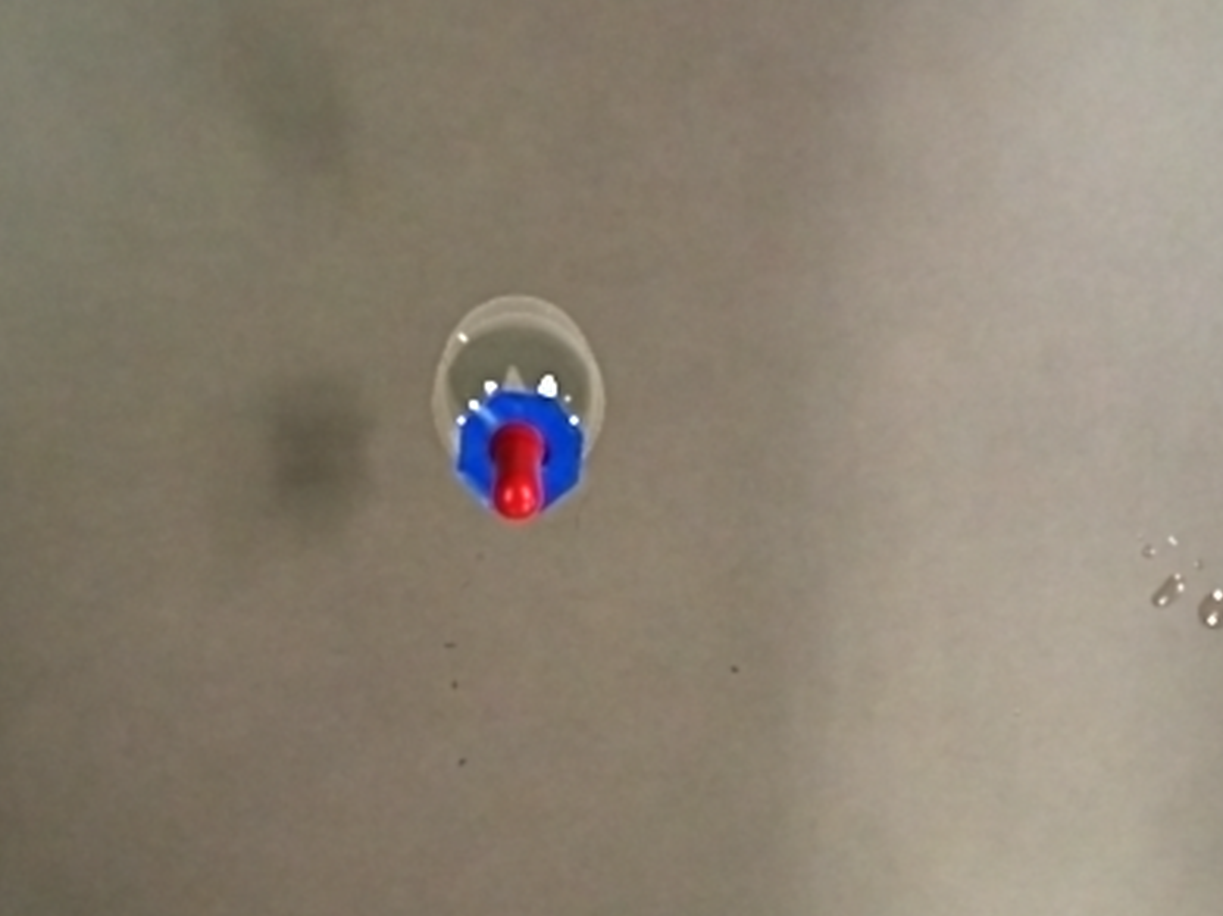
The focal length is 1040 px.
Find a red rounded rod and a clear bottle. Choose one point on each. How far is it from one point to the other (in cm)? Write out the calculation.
Red rounded rod: pixel (511, 470), depth ≈ 26.3 cm
Clear bottle: pixel (539, 386), depth ≈ 32.4 cm
Offset across the image ≈ 2.3 cm
Depth offset = 32.4 − 26.3 = 6.1 cm
Straight-line distance = √(offset across the image² + depth offset²) = √(2.3² + 6.1²) = 6.5 cm
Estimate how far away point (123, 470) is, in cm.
40.9
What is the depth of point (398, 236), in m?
0.386
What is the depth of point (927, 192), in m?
0.385
